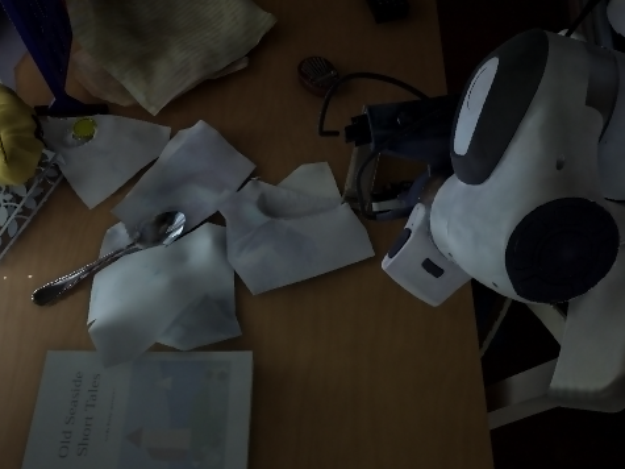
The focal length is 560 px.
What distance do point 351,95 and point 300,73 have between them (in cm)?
7.9

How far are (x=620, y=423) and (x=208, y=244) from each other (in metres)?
1.159

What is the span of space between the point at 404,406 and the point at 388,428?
1.16 inches

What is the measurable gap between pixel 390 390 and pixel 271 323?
151 mm

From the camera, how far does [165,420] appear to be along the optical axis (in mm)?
565

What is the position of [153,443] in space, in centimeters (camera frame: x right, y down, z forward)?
(-15.7, 20.6, 55.5)

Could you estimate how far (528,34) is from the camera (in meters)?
0.372

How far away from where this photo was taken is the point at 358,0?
0.902 m

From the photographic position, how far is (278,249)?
2.186 feet

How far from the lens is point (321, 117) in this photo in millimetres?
486

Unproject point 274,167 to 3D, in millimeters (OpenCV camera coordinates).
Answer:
(-50, -88, 745)

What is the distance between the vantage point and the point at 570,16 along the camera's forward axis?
3.036 ft

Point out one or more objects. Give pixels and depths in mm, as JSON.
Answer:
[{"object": "white crumpled paper", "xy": [195, 190], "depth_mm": 709}, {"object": "paperback", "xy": [191, 411], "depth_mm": 568}, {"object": "white napkin", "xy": [132, 140], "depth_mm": 740}, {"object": "beige cloth", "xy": [125, 21], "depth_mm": 806}]

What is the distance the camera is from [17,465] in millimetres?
564

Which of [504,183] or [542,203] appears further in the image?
[504,183]

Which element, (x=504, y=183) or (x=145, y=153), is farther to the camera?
(x=145, y=153)

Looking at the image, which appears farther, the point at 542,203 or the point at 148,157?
the point at 148,157

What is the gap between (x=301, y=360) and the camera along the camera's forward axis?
2.048ft
